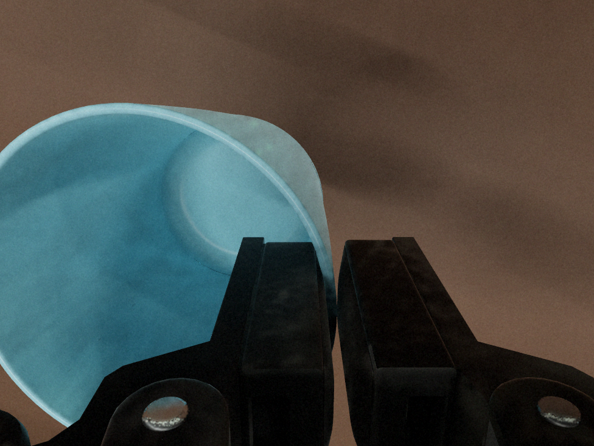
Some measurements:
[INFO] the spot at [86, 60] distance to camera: 283 mm
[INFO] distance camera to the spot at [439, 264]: 294 mm
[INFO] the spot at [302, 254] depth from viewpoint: 96 mm
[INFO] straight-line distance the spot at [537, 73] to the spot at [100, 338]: 244 mm
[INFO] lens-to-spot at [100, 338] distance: 128 mm
